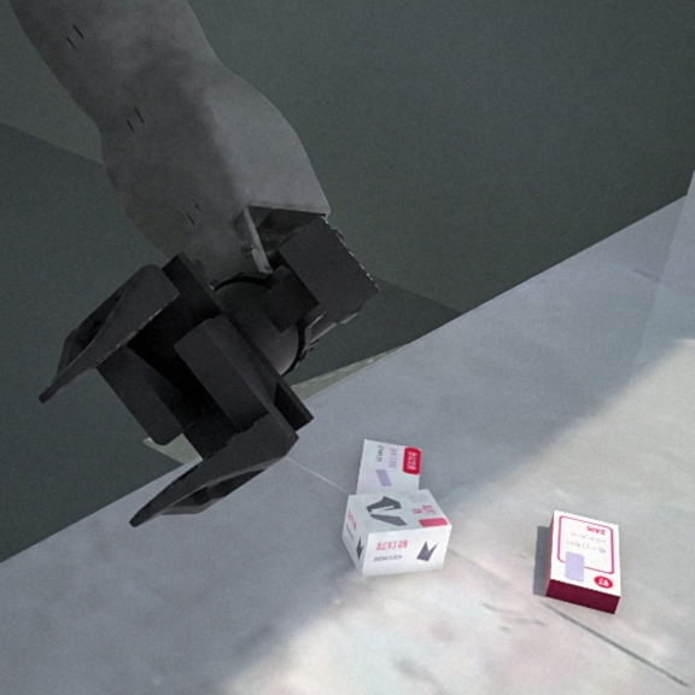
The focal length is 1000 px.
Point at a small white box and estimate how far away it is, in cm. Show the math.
Pixel: (398, 521)
Endpoints: (341, 537), (451, 528)
Apparent span = sqrt((451 - 341)^2 + (537 - 528)^2) = 110 px
Physical span ≈ 6.6 cm
Distance from the camera = focal length * physical span / apparent span = 1000 * 6.6 / 110 = 60.0 cm
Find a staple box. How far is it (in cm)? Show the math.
Pixel: (580, 542)
Endpoints: (547, 560), (618, 564)
Apparent span = sqrt((618 - 547)^2 + (564 - 560)^2) = 71 px
Physical span ≈ 4.0 cm
Distance from the camera = focal length * physical span / apparent span = 1000 * 4.0 / 71 = 56.3 cm
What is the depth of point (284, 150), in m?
0.618
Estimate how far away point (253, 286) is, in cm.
52.9
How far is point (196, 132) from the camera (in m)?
0.582
